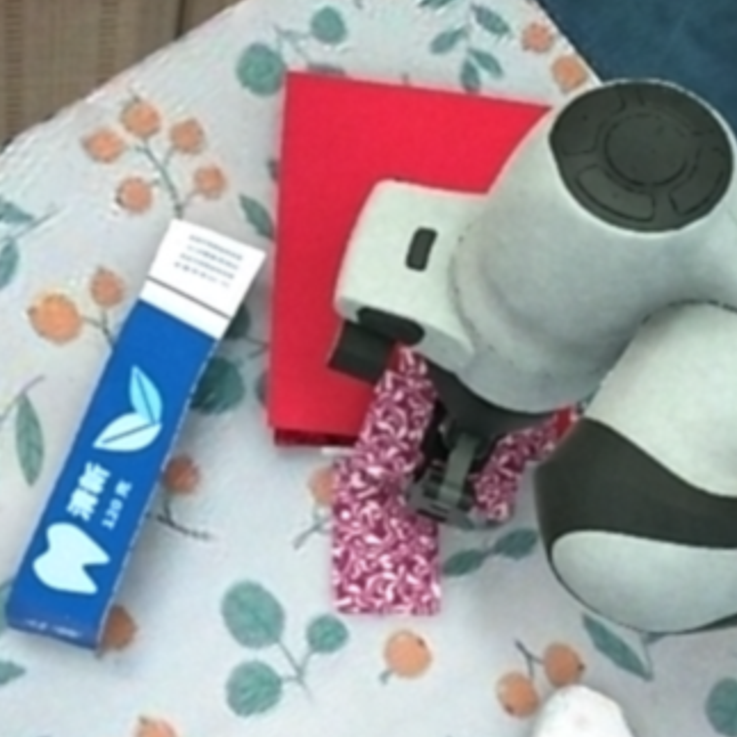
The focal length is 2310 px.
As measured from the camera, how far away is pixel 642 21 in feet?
4.469

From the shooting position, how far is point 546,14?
4.442 feet

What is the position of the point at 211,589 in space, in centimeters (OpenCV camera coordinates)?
(-8.2, 11.5, 119.7)

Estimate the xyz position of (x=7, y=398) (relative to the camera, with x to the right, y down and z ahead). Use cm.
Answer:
(-19.0, 1.6, 121.7)

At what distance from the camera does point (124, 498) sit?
116.4 cm

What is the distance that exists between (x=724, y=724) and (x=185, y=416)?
329 mm

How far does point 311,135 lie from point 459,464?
0.265 m

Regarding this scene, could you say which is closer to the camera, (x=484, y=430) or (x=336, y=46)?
(x=484, y=430)

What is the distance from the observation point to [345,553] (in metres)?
1.213

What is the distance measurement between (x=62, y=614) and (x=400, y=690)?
183mm

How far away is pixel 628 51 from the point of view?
1.353 metres

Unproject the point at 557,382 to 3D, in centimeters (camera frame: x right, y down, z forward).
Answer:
(8.2, 0.6, 99.7)

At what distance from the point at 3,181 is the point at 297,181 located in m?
0.160

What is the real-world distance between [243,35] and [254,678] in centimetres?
37.2

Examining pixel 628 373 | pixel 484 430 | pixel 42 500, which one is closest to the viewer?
pixel 628 373

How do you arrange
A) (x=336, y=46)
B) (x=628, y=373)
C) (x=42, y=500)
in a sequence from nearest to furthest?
(x=628, y=373), (x=42, y=500), (x=336, y=46)

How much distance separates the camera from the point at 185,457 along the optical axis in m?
1.221

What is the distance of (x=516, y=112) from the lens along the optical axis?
1.309 m

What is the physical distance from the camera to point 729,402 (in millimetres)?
891

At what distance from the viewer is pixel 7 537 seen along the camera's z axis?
1.191m

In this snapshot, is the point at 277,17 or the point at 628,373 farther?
the point at 277,17

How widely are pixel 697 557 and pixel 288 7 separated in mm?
563
